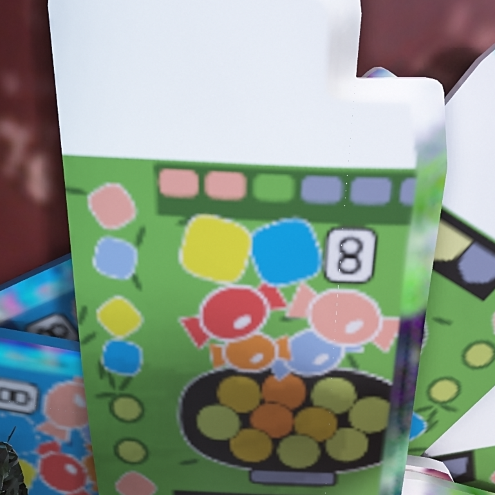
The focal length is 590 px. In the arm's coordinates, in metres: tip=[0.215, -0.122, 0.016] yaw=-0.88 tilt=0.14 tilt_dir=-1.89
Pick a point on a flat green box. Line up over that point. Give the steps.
Flat green box: pixel (271, 334)
Where the gripper would land: (243, 400)
Error right in the image ≈ 0.005 m
Error up in the image ≈ 0.014 m
Image right, in the arm's axes = (cos(yaw), sin(yaw)) = (cos(-0.88), sin(-0.88)) = (0.637, -0.771)
Image up, in the arm's axes = (-sin(yaw), cos(yaw)) = (0.771, 0.637)
Move = error right × image right + error up × image up = 0.005 × (0.637, -0.771) + 0.014 × (0.771, 0.637) = (0.014, 0.005) m
Goal = tip + move = (0.215, -0.122) + (0.014, 0.005) = (0.229, -0.117) m
Distance to move = √(0.014² + 0.005²) = 0.015 m
Lined up already (within 0.02 m)? 0.015 < 0.02, so yes
